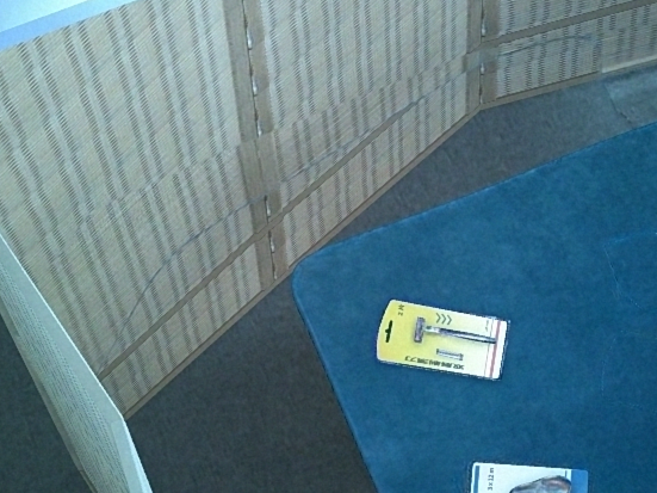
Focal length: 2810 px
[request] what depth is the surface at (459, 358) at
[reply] About 4.28 meters from the camera.
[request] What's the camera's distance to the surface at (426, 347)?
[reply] Maybe 4.30 meters.
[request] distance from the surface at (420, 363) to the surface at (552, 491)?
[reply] roughly 0.28 meters
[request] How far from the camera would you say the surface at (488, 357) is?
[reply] Looks like 4.29 meters.
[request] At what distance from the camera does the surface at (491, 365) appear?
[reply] Maybe 4.28 meters.
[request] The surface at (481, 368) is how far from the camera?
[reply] Roughly 4.28 meters.
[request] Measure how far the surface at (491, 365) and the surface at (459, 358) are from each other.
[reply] About 0.05 meters apart.
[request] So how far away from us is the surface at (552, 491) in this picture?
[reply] 4.20 meters from the camera.
